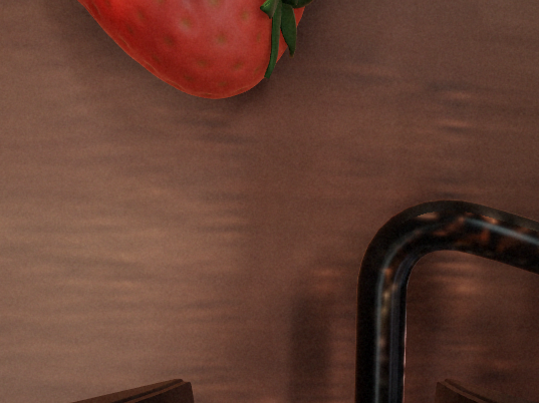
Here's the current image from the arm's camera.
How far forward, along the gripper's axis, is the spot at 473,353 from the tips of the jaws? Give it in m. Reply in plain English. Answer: Measured along the approach axis, the fingertips are short of the spot at 473,353 by 0.03 m.
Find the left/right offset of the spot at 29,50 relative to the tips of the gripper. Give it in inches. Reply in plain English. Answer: To be in line with the spot at 29,50, the fingertips should slide 2 in left.
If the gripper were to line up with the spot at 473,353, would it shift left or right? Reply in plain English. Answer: Horizontally, the spot at 473,353 is offset from the gripper to the right.
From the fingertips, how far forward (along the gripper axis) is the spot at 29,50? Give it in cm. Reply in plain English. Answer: In the gripper's forward direction, the gap from the tips to the spot at 29,50 measures 5 cm.
